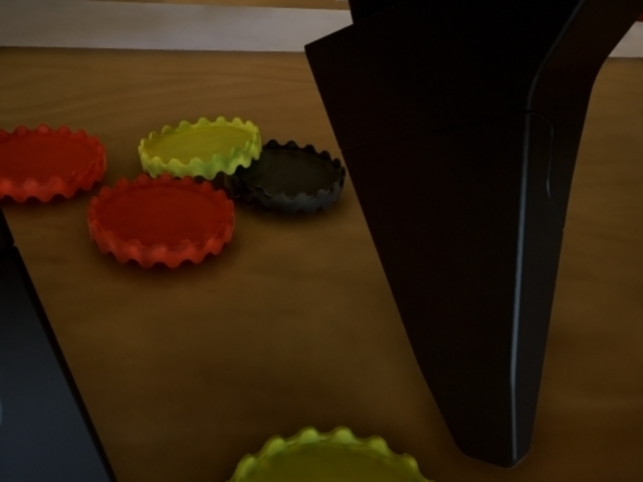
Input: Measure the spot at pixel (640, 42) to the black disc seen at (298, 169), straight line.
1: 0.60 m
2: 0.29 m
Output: 2
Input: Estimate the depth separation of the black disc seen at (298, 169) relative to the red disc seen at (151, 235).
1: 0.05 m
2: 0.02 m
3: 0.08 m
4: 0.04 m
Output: 4
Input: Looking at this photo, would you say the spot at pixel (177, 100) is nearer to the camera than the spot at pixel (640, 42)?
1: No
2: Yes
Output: 2
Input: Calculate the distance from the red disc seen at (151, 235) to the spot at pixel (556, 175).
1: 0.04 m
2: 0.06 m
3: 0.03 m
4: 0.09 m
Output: 4
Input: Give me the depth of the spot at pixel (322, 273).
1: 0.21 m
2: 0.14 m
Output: 2
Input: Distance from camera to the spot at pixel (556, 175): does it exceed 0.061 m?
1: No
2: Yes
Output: 2
